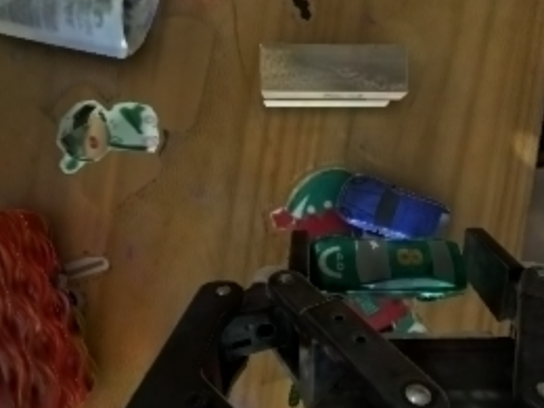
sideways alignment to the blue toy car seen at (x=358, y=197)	Left 0.4cm
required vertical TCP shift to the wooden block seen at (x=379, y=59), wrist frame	Up 7.8cm
